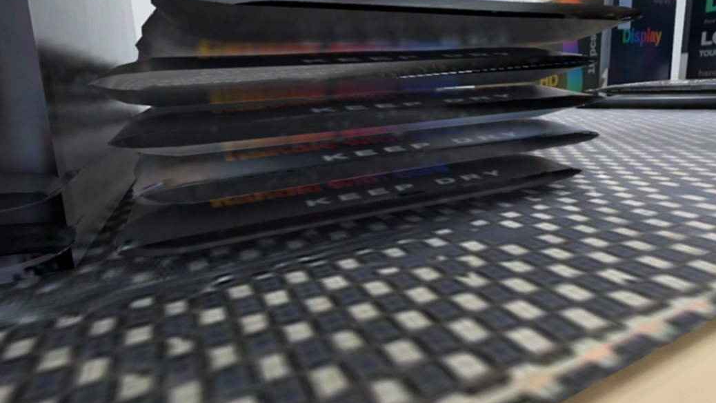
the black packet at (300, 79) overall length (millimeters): 104
